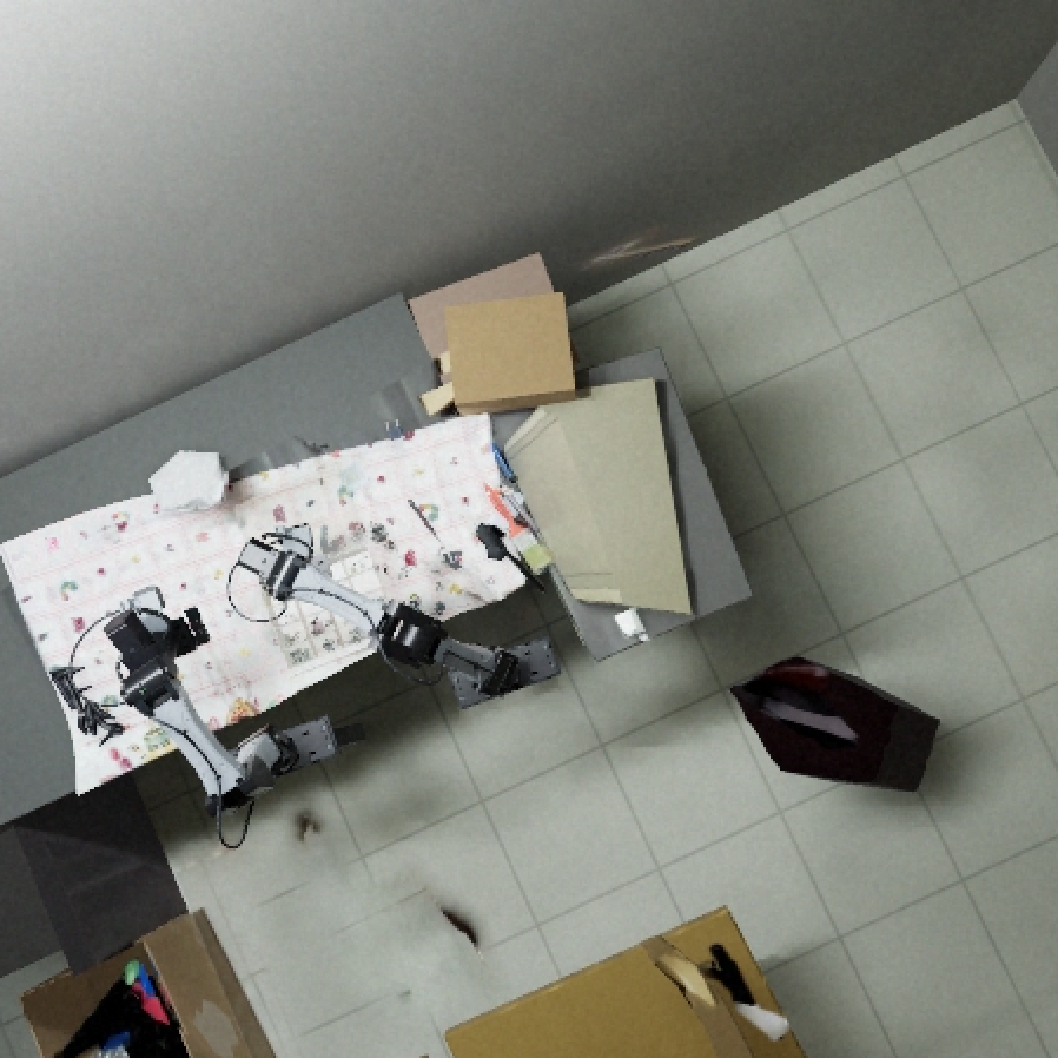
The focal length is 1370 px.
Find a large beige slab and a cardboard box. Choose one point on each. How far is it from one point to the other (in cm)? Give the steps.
Large beige slab: at (623, 496), depth ≈ 267.0 cm
Cardboard box: at (524, 368), depth ≈ 259.2 cm
Gap in the image plane ≈ 30.8 cm
Depth gap = 267.0 - 259.2 = 7.8 cm
Distance = √(gap in the image plane² + depth gap²) = √(30.8² + 7.8²) = 31.8 cm
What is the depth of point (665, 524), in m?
2.65
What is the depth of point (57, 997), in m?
3.19
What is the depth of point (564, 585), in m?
2.69
